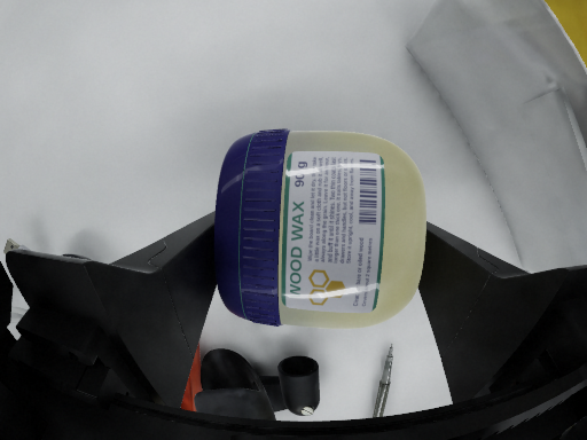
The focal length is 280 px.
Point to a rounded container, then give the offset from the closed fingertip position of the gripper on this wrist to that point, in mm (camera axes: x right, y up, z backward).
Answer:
(308, 237), offset (-4, -3, 30)

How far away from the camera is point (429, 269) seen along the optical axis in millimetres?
88

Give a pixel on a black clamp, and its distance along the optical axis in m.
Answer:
(299, 384), 0.128 m

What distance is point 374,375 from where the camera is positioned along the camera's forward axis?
6.00 inches

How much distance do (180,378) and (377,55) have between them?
0.618ft

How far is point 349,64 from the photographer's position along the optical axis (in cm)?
14.7

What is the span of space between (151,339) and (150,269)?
1.6cm

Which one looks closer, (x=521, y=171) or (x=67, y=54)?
(x=521, y=171)

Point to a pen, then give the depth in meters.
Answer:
(385, 380), 0.145 meters

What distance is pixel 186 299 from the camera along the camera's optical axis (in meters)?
0.07

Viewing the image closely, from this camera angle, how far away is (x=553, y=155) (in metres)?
0.09

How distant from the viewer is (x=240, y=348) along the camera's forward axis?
0.497 ft

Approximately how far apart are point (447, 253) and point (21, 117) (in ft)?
1.01

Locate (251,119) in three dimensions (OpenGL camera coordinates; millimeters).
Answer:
(-23, 56, -148)

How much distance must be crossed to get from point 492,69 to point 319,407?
0.716ft

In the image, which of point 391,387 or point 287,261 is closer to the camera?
point 287,261

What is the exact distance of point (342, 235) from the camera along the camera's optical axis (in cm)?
7.8

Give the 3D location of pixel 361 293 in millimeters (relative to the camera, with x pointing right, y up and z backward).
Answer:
(20, -22, -79)

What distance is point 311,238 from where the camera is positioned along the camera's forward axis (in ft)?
0.26

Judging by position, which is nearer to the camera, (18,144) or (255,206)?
(255,206)
